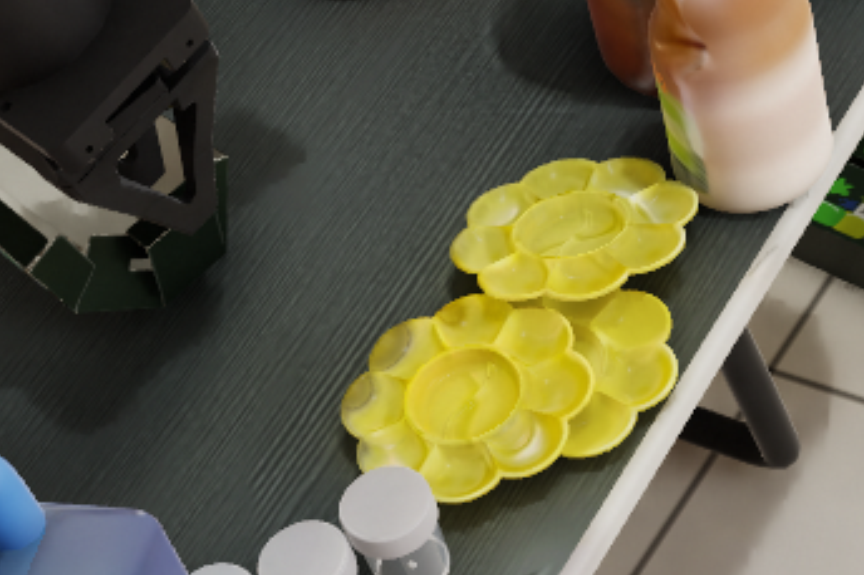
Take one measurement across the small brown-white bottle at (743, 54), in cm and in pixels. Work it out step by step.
Actual span ≈ 5.2 cm
Edges: (653, 72), (815, 40)
Apparent span = sqrt((815 - 653)^2 + (72 - 40)^2) = 165 px
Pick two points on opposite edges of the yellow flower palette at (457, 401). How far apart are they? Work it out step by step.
Actual span ≈ 7.7 cm
Edges: (359, 443), (577, 352)
Apparent span = sqrt((577 - 359)^2 + (443 - 352)^2) = 236 px
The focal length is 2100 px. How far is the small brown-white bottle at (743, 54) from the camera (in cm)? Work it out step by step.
Distance from the camera = focal length * actual span / apparent span = 2100 * 5.2 / 165 = 66.2 cm
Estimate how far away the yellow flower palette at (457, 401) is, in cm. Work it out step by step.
Distance from the camera = focal length * actual span / apparent span = 2100 * 7.7 / 236 = 68.5 cm
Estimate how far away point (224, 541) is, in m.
0.702
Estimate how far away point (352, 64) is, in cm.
82.8
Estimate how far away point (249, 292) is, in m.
0.769
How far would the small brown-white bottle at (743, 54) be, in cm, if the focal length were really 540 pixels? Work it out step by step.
Distance from the camera = focal length * actual span / apparent span = 540 * 5.2 / 165 = 17.0 cm
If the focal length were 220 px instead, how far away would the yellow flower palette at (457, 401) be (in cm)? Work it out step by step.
Distance from the camera = focal length * actual span / apparent span = 220 * 7.7 / 236 = 7.2 cm
